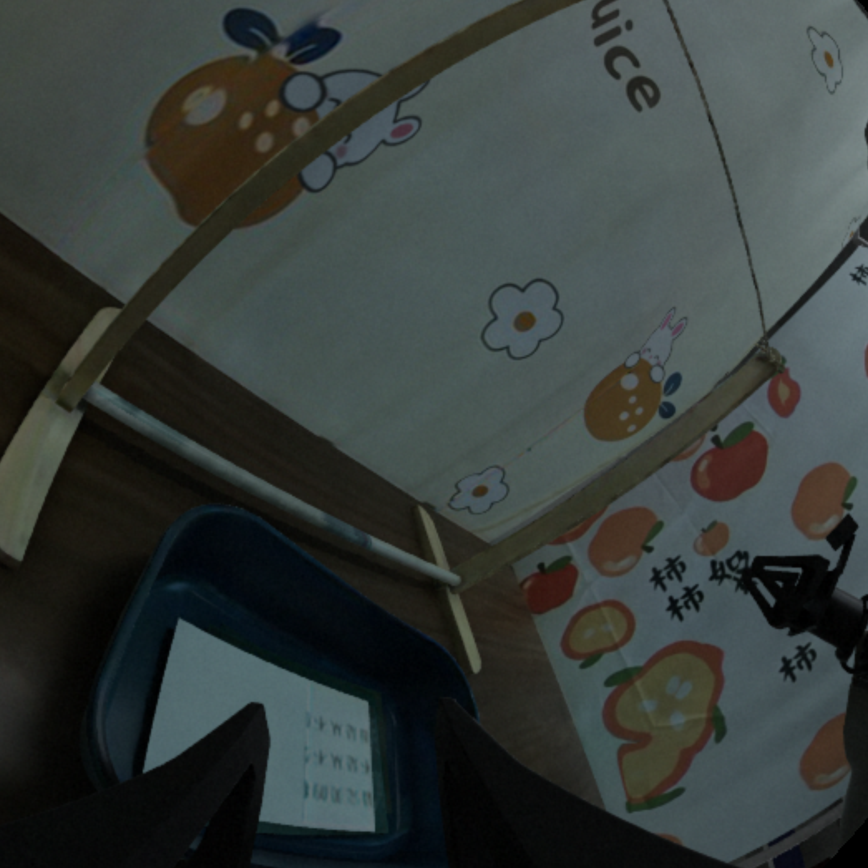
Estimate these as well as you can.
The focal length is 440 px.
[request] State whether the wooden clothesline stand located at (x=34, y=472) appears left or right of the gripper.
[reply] left
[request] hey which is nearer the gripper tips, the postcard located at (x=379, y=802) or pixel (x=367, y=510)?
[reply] the postcard located at (x=379, y=802)
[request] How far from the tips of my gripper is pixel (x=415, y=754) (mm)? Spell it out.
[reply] two hundred thirty-seven millimetres
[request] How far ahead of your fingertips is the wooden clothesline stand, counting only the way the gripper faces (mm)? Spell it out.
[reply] ninety-three millimetres
